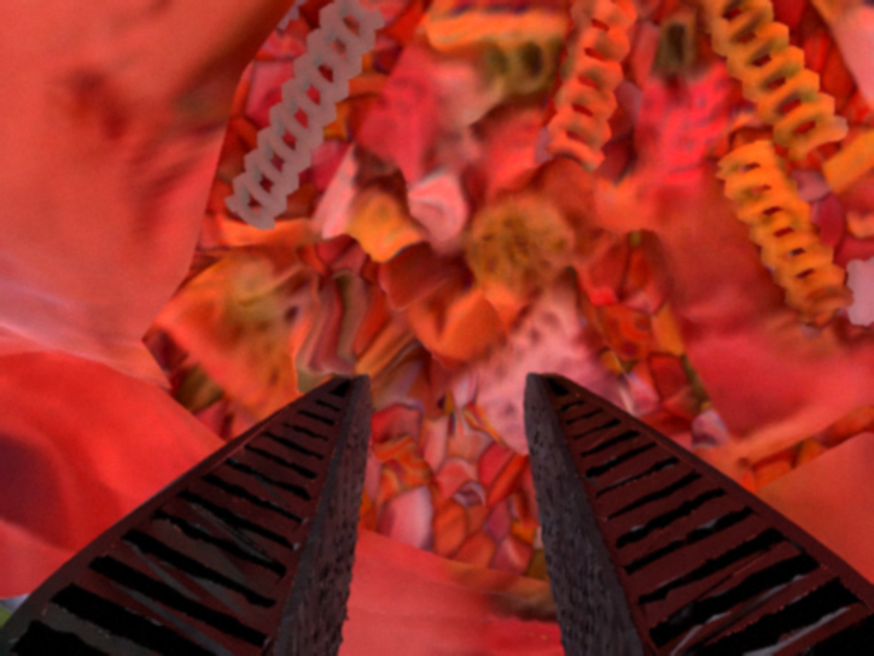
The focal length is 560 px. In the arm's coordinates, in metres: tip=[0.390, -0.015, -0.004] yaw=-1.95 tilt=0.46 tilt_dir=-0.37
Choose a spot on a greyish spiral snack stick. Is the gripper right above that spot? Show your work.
Greyish spiral snack stick: at (239, 197)
Where the gripper would land: (444, 324)
Offset right in the picture ≈ -0.047 m
Offset up in the picture ≈ 0.033 m
Picture right, in the arm's axes = (cos(yaw), sin(yaw)) = (cos(-1.95), sin(-1.95)) = (-0.370, -0.929)
Picture up, in the arm's axes = (-sin(yaw), cos(yaw)) = (0.929, -0.370)
Move = offset right · picture right + offset up · picture up = -0.047 · (-0.370, -0.929) + 0.033 · (0.929, -0.370) = (0.048, 0.031) m
Target = tip + move = (0.390, -0.015) + (0.048, 0.031) = (0.438, 0.016) m
Distance to move = √(0.048² + 0.031²) = 0.057 m
Lined up (within 0.02 m)? 0.057 ≥ 0.02, so no
